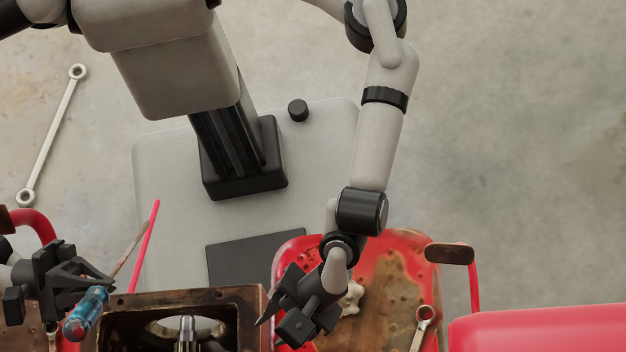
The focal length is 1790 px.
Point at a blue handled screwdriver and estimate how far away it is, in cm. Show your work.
Pixel: (88, 317)
Edge pixels: (76, 305), (97, 319)
Apparent size = sqrt((97 - 76)^2 + (319 - 305)^2) = 25 px
Actual size ≈ 3.3 cm
Depth = focal length * actual size / apparent size = 1790 * 3.3 / 25 = 236.3 cm
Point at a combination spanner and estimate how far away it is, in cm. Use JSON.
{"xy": [418, 340], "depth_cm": 265.2}
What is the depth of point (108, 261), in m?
3.735
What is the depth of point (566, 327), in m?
1.957
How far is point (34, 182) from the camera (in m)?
3.833
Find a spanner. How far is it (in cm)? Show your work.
Pixel: (73, 82)
Edge pixels: (21, 206), (81, 63)
Apparent size = sqrt((81 - 21)^2 + (206 - 63)^2) = 155 px
Actual size ≈ 35.3 cm
Depth = focal length * actual size / apparent size = 1790 * 35.3 / 155 = 407.7 cm
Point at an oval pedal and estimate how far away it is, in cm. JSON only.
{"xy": [438, 255], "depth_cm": 262.2}
